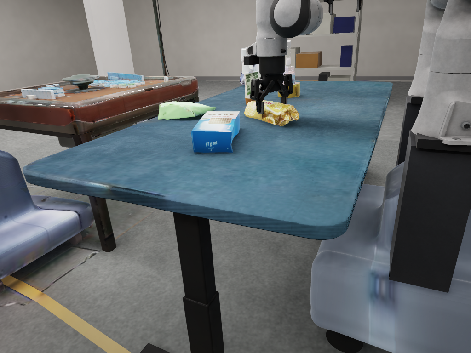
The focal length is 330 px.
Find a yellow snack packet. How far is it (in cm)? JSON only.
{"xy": [287, 114], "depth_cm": 93.4}
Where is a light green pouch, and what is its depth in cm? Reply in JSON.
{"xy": [182, 111], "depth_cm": 107.5}
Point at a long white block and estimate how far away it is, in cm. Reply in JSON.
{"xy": [42, 93], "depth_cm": 182.0}
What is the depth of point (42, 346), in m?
1.224
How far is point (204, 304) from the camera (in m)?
0.847
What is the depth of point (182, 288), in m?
1.465
